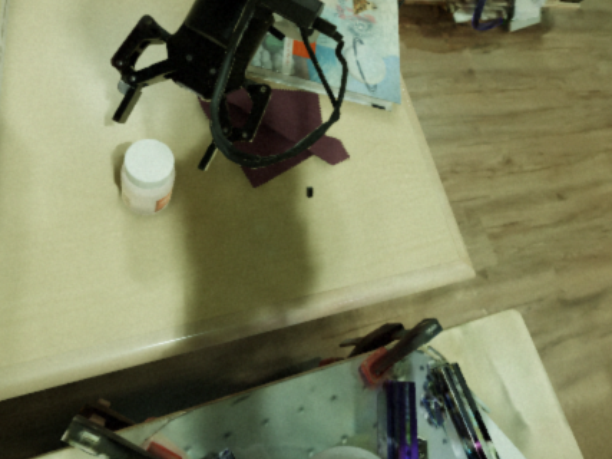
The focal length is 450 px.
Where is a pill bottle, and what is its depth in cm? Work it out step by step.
Position in the image: (148, 202)
Opposite edges: (121, 187), (171, 191)
Size in pixels = √((171 − 121)² + (191 − 187)²) = 50 px
Physical size ≈ 4.7 cm
Distance = focal length × physical size ÷ size in pixels = 450 × 4.7 ÷ 50 = 42.3 cm
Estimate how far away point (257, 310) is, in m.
0.480
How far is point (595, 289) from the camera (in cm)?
165.8
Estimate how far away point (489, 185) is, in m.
1.683
